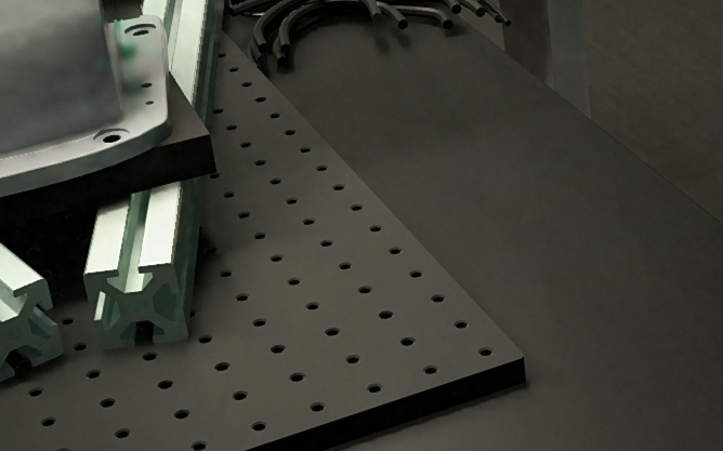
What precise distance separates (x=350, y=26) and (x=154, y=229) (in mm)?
354

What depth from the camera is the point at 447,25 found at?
107.2 cm

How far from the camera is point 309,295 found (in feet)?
2.618

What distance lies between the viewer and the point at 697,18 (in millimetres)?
2923

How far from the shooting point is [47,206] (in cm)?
81.2

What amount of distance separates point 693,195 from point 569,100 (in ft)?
3.032

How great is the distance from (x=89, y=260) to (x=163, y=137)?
0.263 ft

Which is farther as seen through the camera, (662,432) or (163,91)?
(163,91)

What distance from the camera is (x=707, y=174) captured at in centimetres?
243.6

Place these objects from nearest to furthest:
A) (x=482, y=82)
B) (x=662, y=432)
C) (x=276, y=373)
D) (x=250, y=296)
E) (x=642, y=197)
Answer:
(x=662, y=432) → (x=276, y=373) → (x=250, y=296) → (x=642, y=197) → (x=482, y=82)

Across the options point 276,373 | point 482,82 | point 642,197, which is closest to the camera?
point 276,373

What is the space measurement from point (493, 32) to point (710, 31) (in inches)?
14.50

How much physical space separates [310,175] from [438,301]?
146 mm

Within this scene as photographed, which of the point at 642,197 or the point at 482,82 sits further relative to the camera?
the point at 482,82

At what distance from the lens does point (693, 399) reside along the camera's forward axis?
71.1 cm

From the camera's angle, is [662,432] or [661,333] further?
[661,333]

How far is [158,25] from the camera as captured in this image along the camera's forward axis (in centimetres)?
93.3

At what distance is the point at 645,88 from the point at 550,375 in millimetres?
2023

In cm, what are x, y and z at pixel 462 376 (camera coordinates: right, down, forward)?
(4.2, 6.3, 72.5)

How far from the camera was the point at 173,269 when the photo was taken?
0.761 m

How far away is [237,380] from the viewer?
0.744 meters

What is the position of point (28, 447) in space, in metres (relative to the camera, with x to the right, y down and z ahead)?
(-0.136, 0.090, 0.721)

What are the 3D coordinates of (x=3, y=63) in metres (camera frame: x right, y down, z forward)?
(-0.160, -0.073, 0.794)
